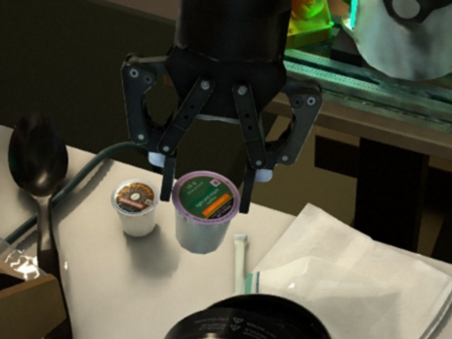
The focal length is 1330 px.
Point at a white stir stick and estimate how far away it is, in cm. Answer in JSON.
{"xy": [239, 281], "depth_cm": 136.1}
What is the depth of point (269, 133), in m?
2.661
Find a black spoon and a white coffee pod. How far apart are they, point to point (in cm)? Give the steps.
Black spoon: at (26, 158), depth ≈ 144.9 cm
White coffee pod: at (139, 196), depth ≈ 137.4 cm
Gap across the image ≈ 14.0 cm
Depth gap = 144.9 − 137.4 = 7.5 cm
Straight-line distance = √(gap across the image² + depth gap²) = √(14.0² + 7.5²) = 15.9 cm
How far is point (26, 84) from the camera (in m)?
2.707
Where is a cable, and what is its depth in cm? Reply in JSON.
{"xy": [93, 164], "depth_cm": 144.1}
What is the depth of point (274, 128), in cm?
267.0
